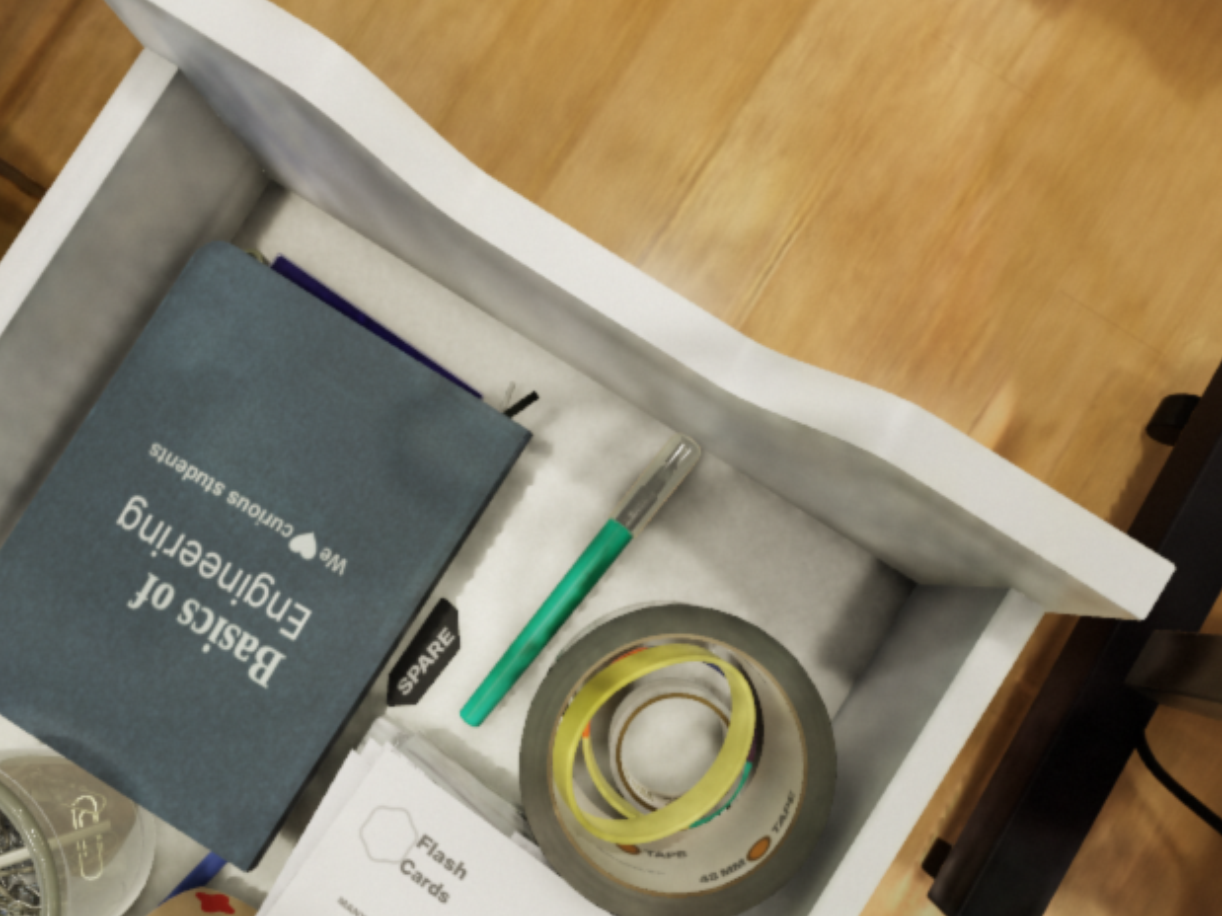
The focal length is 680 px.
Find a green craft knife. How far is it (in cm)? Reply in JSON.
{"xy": [587, 571], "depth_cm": 24.6}
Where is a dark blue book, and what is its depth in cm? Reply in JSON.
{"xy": [316, 460], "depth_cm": 23.2}
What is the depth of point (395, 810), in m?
0.217
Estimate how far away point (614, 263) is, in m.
0.188
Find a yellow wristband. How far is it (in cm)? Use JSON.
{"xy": [599, 689], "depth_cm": 20.3}
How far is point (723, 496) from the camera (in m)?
0.259
